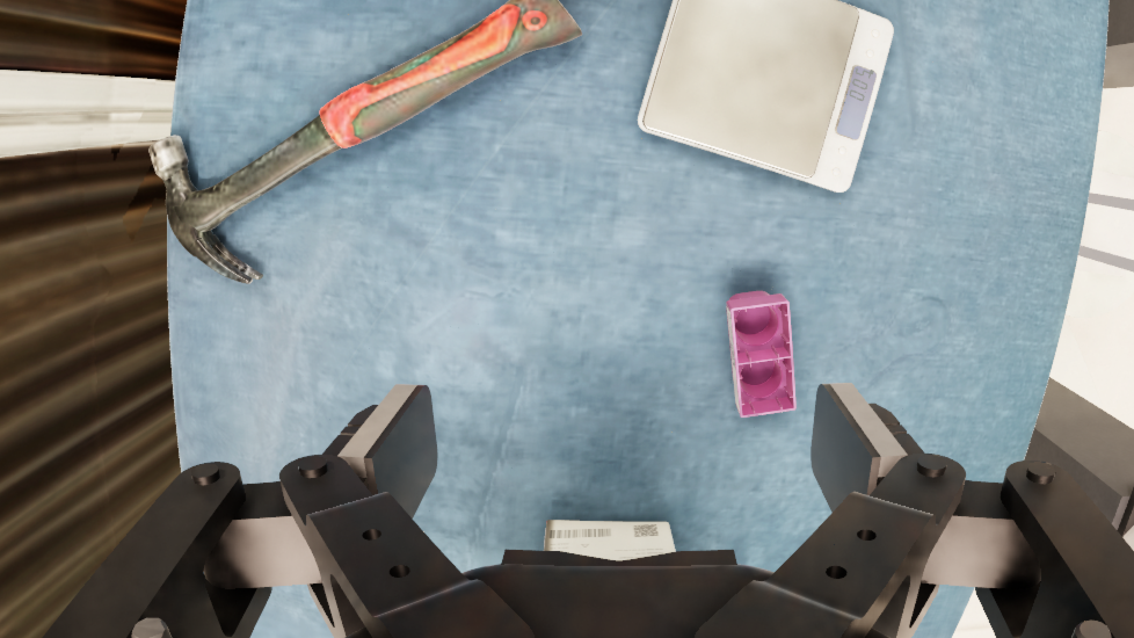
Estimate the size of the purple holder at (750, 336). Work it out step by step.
Physical size ≈ 6.9 cm
Edge pixels: (756, 291), (767, 414)
Size in the image = √((767 − 756)² + (414 − 291)²) = 123 px
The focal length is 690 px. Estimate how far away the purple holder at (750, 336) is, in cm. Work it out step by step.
Distance from the camera = focal length × physical size / size in the image = 690 × 6.9 / 123 = 38.7 cm
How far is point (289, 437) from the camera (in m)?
0.408
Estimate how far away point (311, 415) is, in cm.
40.5
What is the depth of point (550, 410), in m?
0.402
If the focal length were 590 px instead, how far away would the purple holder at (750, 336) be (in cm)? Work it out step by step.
Distance from the camera = focal length × physical size / size in the image = 590 × 6.9 / 123 = 33.1 cm
